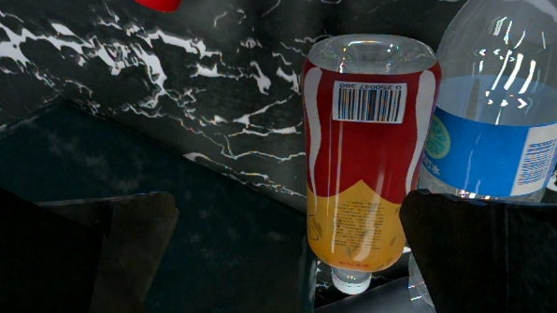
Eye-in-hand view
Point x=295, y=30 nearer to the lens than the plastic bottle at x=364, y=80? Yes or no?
No.
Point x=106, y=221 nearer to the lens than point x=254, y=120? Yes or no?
Yes.
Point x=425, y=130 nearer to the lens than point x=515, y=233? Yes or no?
No.
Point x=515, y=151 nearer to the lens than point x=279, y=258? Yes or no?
Yes.
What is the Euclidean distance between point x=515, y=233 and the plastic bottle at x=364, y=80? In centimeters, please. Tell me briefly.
Just about 9.1 centimeters.
